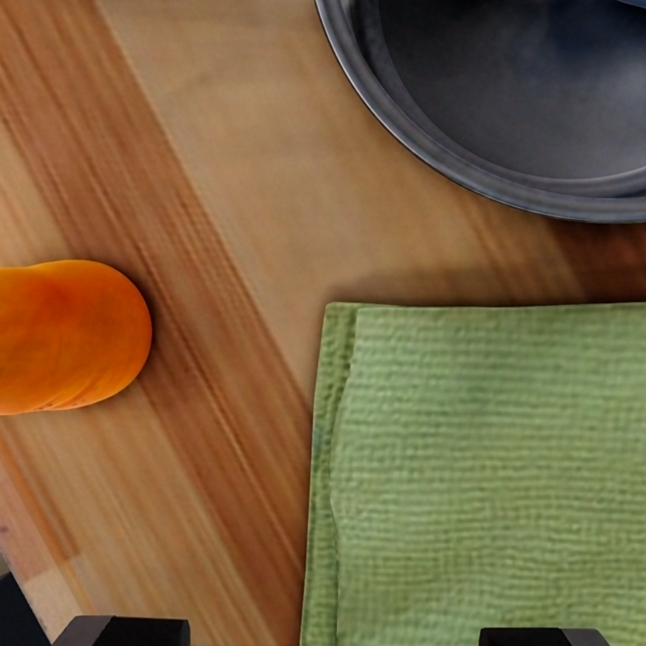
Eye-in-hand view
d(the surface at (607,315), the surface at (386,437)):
4.7 cm
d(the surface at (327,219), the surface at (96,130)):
5.3 cm
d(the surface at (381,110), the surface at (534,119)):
3.9 cm
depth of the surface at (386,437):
11.8 cm
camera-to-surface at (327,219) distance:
12.6 cm
